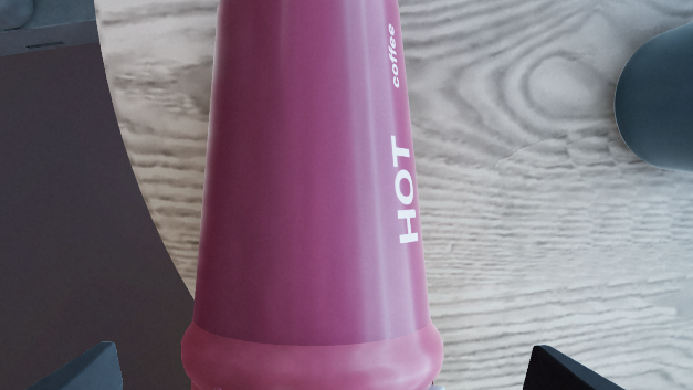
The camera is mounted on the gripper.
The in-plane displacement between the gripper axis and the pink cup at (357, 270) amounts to 11mm right and 3mm up.
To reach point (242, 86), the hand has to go left.
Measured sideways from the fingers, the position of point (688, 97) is 135mm right.
